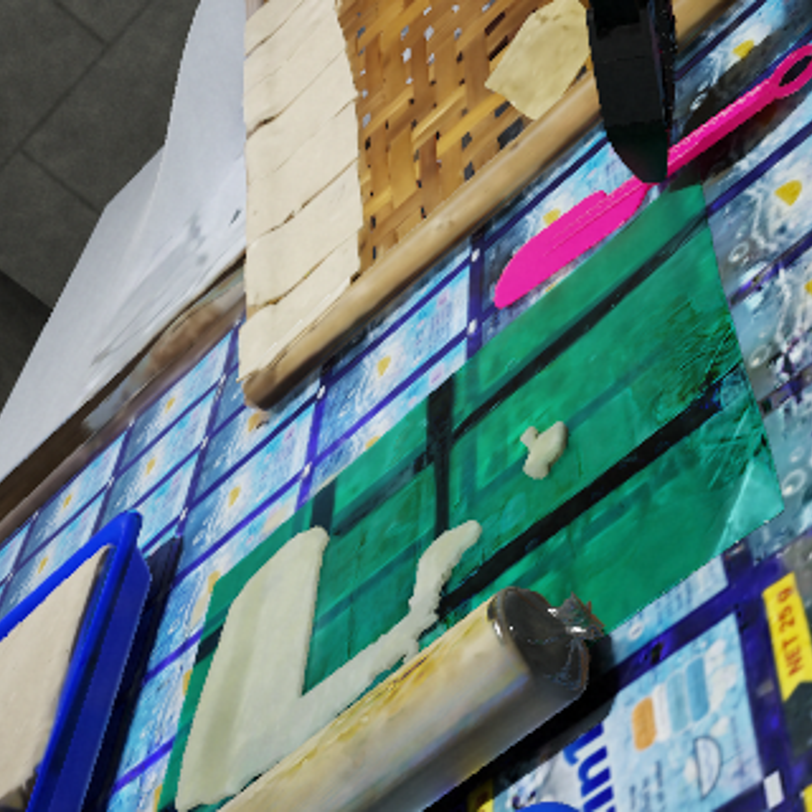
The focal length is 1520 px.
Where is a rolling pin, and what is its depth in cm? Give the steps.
Position in the image: (381, 765)
Endpoints: (384, 680), (462, 781)
Apparent size = sqrt((462 - 384)**2 + (781 - 680)**2) = 128 px
Real size ~ 4.2 cm
Depth = focal length * real size / apparent size = 1520 * 4.2 / 128 = 49.9 cm
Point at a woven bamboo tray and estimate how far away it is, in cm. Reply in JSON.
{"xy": [392, 196], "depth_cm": 93.7}
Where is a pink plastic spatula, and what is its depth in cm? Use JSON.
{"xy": [559, 237], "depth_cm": 76.3}
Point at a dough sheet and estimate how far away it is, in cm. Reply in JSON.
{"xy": [242, 732], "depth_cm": 67.1}
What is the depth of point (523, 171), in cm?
84.4
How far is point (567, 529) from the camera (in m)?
0.576
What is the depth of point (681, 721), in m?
0.454
